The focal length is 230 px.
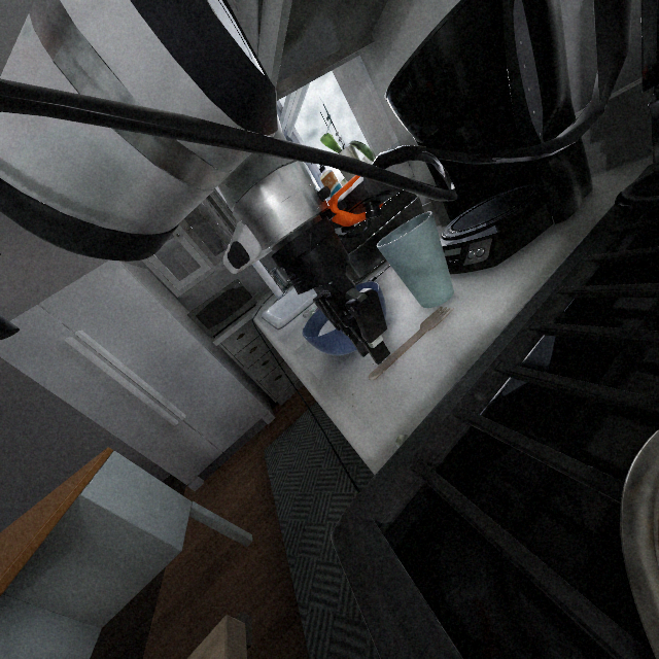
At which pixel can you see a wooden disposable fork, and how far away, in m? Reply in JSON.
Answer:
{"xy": [441, 314], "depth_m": 0.343}

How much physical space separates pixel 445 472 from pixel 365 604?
0.330ft

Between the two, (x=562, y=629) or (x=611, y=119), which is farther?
(x=611, y=119)

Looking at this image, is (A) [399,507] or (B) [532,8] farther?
(B) [532,8]

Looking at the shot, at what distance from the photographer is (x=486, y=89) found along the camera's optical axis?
0.313 meters

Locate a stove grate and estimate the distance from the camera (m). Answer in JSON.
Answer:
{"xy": [377, 592], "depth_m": 0.125}

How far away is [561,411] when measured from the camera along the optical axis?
0.171 metres

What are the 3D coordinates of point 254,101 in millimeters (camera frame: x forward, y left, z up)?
(131, 42, 129)

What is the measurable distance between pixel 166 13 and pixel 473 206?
559 mm

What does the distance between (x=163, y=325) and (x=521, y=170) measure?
2.108m

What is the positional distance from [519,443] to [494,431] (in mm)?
14

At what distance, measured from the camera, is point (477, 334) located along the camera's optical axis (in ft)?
0.900

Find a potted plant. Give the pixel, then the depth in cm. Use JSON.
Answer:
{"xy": [367, 151], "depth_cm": 82.1}

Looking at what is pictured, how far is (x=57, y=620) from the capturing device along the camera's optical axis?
0.810 meters

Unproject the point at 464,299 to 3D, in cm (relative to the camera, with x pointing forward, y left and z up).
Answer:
(34.4, -20.1, 4.5)

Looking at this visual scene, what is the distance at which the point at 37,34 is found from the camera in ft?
0.324

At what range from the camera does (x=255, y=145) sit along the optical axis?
52 mm

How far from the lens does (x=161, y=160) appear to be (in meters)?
0.127

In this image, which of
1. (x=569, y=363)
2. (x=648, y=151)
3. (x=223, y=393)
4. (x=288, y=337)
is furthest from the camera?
(x=223, y=393)

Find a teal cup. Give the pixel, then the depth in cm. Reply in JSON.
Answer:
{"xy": [416, 238], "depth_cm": 31.2}

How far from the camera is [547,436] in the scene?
0.165m
